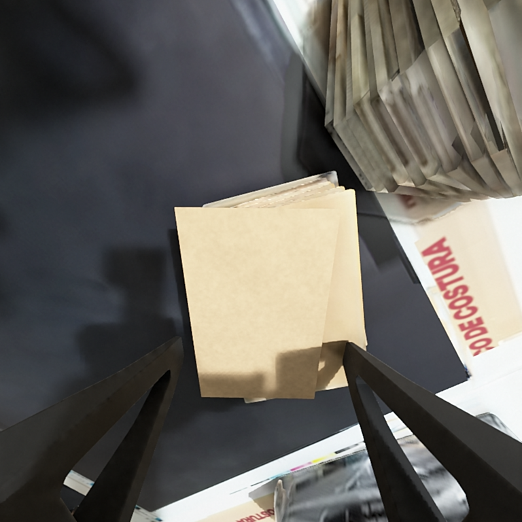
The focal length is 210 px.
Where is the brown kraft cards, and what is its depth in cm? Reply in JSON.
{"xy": [283, 260], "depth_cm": 8.6}
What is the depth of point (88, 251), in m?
0.13
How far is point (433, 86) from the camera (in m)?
0.08
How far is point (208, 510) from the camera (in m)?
0.25
